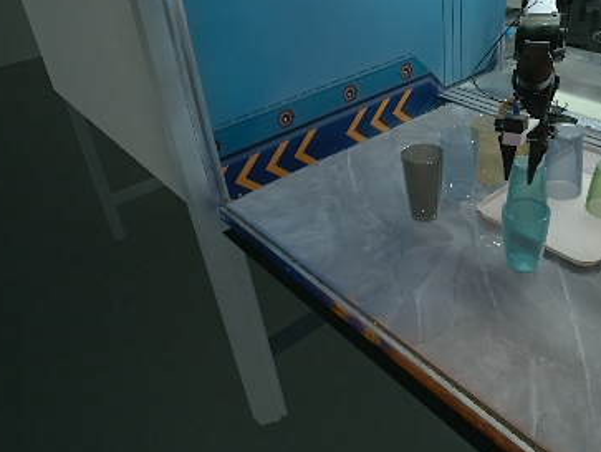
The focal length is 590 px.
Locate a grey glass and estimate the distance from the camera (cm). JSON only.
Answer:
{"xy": [423, 194], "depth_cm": 110.7}

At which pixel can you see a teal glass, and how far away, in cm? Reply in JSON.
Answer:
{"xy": [528, 239], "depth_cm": 93.2}

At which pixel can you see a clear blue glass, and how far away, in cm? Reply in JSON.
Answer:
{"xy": [457, 161], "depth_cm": 113.1}

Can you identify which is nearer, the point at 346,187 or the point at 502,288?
the point at 502,288

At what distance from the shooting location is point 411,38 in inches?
59.83

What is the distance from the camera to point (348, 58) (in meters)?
1.432

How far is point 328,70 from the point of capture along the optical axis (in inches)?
55.62

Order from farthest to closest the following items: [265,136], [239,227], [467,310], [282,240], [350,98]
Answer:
[350,98]
[265,136]
[239,227]
[282,240]
[467,310]

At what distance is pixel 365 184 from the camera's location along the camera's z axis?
1301mm

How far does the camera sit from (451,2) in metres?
1.548

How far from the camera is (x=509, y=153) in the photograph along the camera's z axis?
3.192 ft

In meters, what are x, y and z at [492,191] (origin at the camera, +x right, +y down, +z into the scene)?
(0.406, -0.073, 1.209)

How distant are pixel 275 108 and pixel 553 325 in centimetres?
78.8

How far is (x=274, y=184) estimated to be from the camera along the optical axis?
4.466 ft

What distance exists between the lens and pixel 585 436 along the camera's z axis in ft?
2.402

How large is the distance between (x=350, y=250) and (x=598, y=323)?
448 millimetres

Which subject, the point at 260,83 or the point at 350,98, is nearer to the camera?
the point at 260,83

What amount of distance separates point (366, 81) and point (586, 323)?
854 millimetres

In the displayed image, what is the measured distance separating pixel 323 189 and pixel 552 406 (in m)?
0.683

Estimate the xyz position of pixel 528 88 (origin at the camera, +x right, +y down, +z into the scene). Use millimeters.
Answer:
(377, -226, 923)
